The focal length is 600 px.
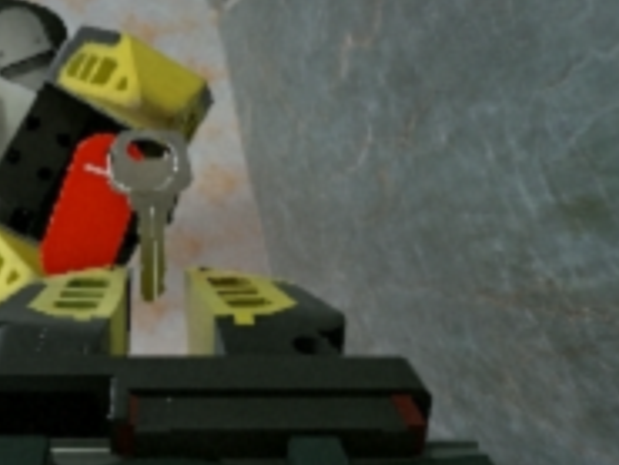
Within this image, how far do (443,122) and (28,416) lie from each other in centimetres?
27.5

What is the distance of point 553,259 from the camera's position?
29.0 centimetres

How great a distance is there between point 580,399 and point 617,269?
7.1 centimetres

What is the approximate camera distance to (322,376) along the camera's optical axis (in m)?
0.100

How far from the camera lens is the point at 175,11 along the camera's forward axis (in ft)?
2.353

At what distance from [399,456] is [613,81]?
0.595ft

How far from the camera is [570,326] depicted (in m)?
0.295

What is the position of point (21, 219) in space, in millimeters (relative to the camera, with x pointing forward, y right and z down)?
(238, -125, -5)

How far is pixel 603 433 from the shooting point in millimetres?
298

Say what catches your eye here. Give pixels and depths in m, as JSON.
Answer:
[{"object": "silver key", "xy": [155, 262], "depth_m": 0.175}, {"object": "red key tag", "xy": [78, 242], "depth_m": 0.166}]

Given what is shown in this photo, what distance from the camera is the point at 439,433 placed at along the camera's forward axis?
443mm

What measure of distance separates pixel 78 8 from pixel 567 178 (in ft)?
2.004

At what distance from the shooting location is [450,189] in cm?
34.4

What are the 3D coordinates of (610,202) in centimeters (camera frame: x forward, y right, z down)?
(25.2, 10.1, -1.5)

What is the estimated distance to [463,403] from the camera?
402 mm
